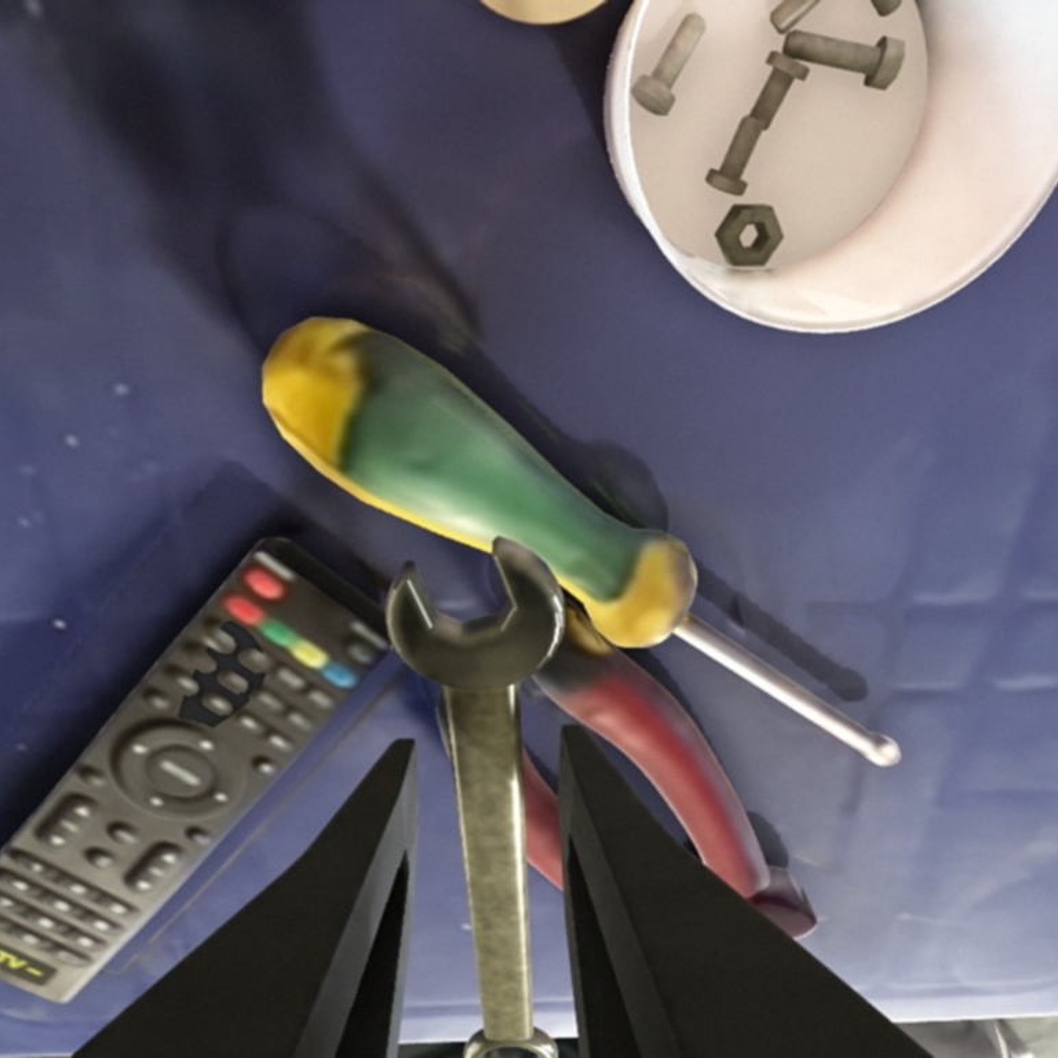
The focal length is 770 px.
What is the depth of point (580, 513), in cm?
16.0
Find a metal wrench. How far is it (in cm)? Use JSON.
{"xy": [488, 766], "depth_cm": 10.7}
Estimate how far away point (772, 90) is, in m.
0.135
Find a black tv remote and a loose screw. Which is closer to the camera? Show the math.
Black tv remote: pixel (65, 868), depth ≈ 20.3 cm
Loose screw: pixel (650, 88), depth ≈ 13.2 cm
Compare the depths: 13.2 < 20.3
Closer to the camera: loose screw
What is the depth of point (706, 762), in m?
0.198
